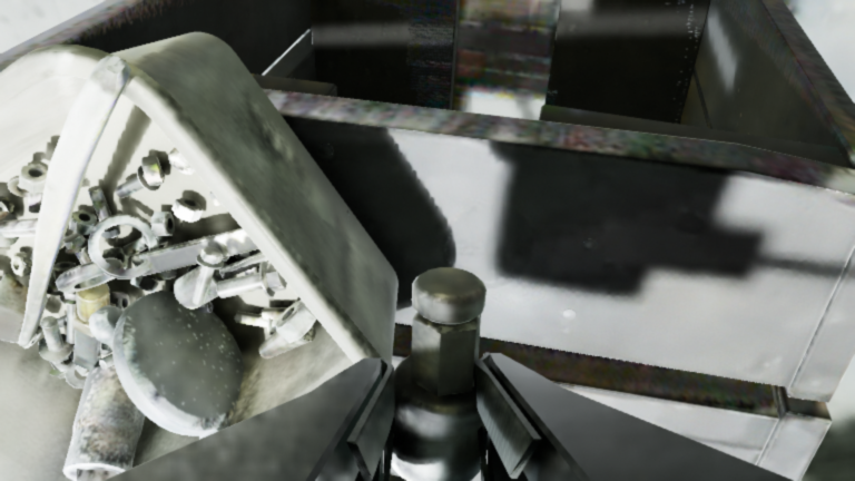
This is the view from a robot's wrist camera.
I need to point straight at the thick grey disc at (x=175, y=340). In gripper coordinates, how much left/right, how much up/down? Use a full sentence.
To line the gripper up with the thick grey disc at (x=175, y=340) in its own frame, it should move 8.8 centimetres to the left and 3.8 centimetres down.
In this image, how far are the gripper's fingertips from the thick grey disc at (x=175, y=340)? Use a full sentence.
The thick grey disc at (x=175, y=340) lies roughly 13.4 centimetres from the fingertips.
